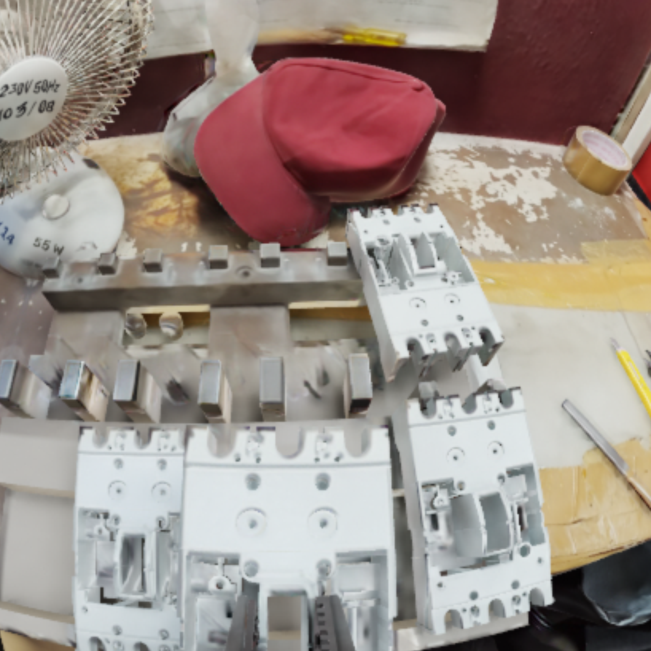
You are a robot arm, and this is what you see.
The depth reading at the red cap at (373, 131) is thirty-nine centimetres.
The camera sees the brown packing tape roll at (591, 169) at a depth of fifty-two centimetres.
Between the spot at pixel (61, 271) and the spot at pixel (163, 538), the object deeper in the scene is the spot at pixel (61, 271).
